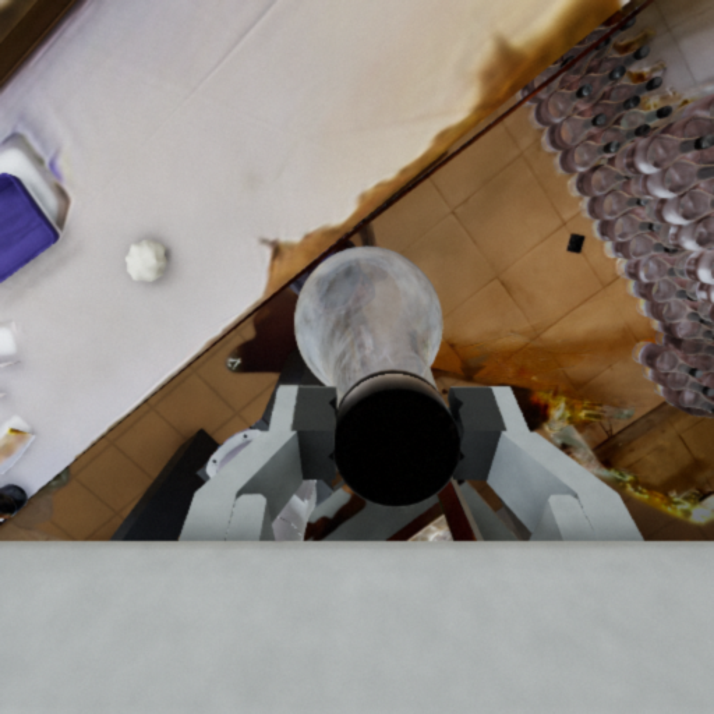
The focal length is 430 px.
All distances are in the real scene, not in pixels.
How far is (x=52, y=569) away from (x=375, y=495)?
0.204 ft

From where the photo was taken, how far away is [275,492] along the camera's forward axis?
0.095 metres

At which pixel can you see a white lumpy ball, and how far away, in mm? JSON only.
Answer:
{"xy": [144, 264], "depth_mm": 380}

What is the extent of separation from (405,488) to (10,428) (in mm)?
494

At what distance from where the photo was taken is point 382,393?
0.096m

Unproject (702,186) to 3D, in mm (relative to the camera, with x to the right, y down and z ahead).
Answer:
(985, -488, 1237)

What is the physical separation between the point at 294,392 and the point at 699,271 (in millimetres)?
1620

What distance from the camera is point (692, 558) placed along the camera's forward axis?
0.210ft

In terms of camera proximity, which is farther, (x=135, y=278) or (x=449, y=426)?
(x=135, y=278)

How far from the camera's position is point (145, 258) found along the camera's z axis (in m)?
0.381

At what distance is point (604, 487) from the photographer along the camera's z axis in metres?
0.082

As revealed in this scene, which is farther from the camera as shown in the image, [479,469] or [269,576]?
[479,469]

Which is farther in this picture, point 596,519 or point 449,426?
point 449,426

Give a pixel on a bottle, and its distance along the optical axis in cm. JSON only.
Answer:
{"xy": [354, 297], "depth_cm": 19.6}

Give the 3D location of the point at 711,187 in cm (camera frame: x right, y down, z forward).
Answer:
(99.3, -47.4, 121.2)

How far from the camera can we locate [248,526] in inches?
2.99

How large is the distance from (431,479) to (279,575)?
0.048m

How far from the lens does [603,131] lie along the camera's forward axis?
144.5 centimetres

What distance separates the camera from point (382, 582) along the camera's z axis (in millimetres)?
60
